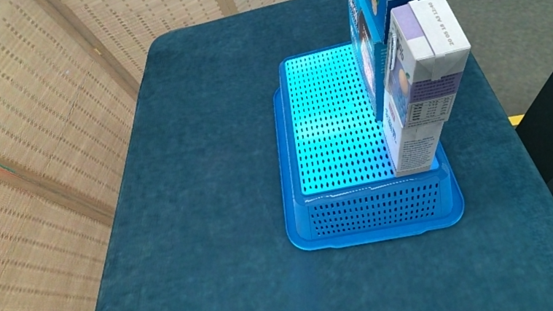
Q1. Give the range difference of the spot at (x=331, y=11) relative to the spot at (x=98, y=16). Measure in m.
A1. Roughly -0.386 m.

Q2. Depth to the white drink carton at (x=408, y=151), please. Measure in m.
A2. It's roughly 0.323 m from the lens.

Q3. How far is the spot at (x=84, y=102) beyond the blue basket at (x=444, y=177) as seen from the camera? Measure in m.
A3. I'd say 0.797 m.

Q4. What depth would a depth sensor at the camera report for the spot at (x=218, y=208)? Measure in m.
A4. Depth: 0.547 m.

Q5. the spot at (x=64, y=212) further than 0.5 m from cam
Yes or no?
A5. Yes

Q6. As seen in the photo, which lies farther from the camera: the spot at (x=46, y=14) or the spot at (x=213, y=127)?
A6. The farther one is the spot at (x=46, y=14).

